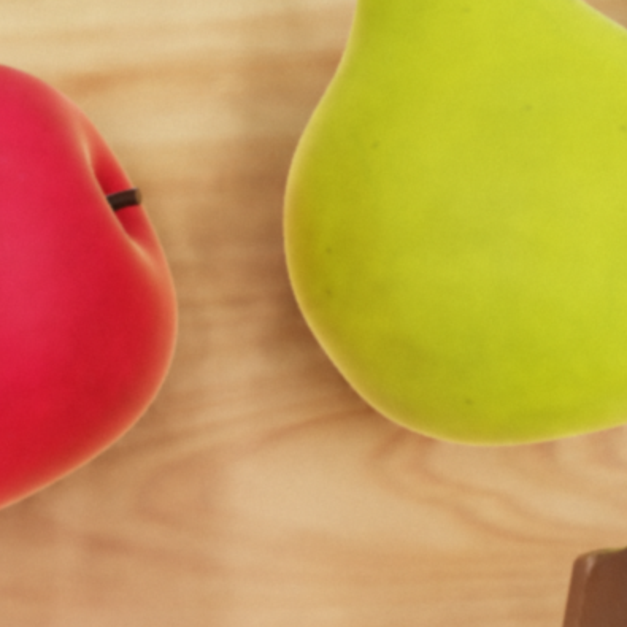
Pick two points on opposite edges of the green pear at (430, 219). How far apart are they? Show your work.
Physical size ≈ 6.1 cm
Edges: (317, 341), (615, 22)
Size in the image = √((615 - 317)² + (341 - 22)²) = 437 px
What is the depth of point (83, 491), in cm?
17.7
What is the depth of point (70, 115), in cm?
14.9
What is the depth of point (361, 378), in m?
0.14
